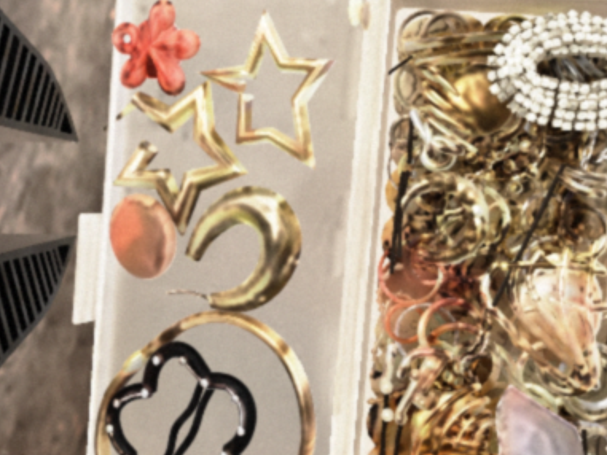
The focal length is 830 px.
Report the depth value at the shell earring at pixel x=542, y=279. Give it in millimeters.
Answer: roughly 204 millimeters
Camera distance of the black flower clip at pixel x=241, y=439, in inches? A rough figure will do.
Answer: roughly 8 inches
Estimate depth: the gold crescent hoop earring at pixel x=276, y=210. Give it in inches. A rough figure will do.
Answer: roughly 8 inches
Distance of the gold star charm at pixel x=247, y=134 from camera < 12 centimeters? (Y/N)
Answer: N
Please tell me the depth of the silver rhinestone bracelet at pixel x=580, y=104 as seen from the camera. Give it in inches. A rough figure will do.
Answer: roughly 8 inches
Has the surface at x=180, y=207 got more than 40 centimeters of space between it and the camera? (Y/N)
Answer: N
